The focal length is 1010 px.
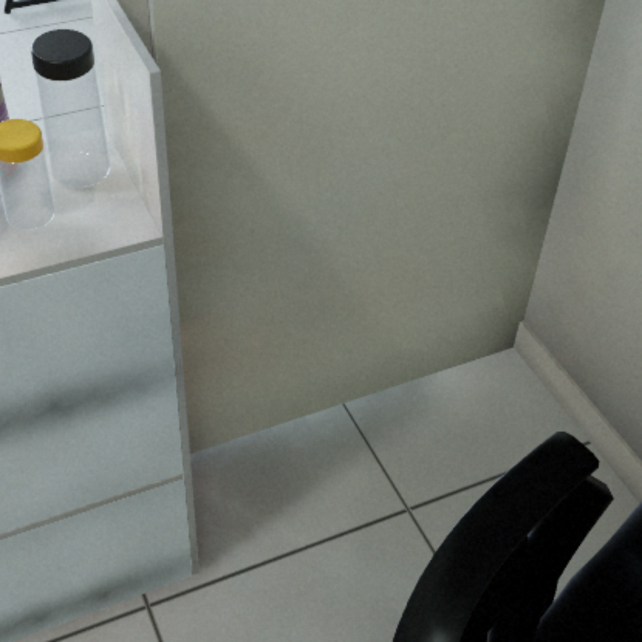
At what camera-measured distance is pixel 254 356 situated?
209.8cm

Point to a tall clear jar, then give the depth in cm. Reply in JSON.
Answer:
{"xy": [65, 121], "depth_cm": 137.6}

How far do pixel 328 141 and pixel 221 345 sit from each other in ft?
1.609

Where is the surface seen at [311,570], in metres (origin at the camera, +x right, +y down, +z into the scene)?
(-0.019, 0.495, 2.043)

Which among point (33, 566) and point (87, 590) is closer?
point (33, 566)

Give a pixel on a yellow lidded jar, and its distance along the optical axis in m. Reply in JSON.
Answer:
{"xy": [14, 181], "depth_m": 1.327}

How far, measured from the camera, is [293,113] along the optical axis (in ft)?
5.610

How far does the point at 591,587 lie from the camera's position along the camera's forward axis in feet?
4.158

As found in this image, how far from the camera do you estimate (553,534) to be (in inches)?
52.84

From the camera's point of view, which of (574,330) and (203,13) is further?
(574,330)

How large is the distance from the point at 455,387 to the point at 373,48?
0.965 meters

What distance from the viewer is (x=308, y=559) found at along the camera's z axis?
6.759 ft

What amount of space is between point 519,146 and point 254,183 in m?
0.572

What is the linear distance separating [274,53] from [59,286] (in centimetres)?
53.1

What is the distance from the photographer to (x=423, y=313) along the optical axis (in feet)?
7.377

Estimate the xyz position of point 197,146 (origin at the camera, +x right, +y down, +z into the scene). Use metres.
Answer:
(-0.206, -0.291, 1.668)

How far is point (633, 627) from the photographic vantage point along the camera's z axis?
4.021 feet

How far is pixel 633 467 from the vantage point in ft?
7.141

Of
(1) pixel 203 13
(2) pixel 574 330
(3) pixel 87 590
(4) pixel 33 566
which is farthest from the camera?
(2) pixel 574 330
